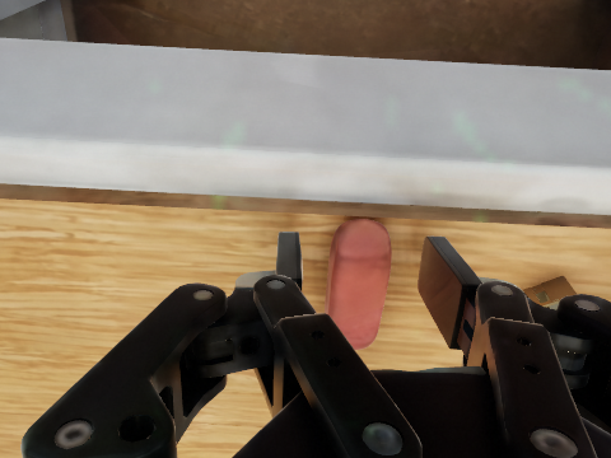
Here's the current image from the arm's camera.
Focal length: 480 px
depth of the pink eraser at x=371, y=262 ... 17.5 centimeters
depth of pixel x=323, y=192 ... 17.9 centimeters
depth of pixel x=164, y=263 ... 18.9 centimeters
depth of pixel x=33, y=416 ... 24.6 centimeters
